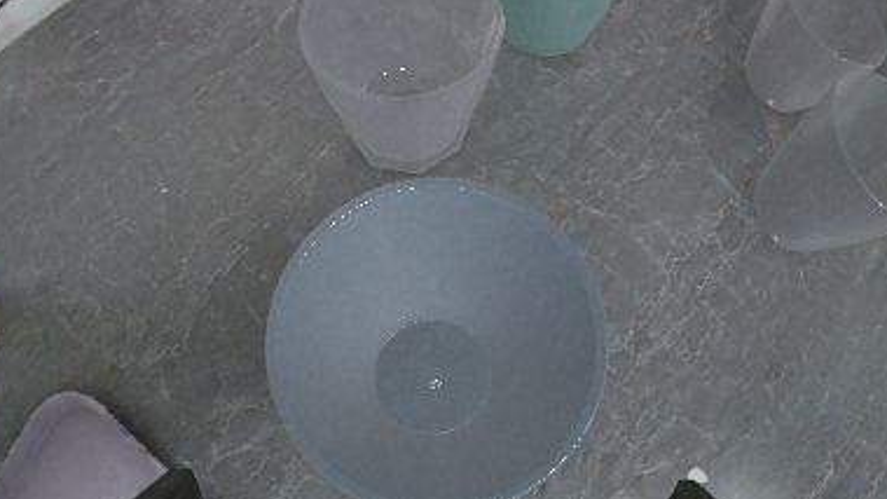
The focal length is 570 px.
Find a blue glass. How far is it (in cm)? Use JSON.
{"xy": [466, 294], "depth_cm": 22.4}
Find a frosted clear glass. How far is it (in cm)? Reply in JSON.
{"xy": [803, 200], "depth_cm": 23.0}
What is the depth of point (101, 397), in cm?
27.2
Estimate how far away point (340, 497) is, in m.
0.260
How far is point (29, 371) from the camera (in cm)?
27.5
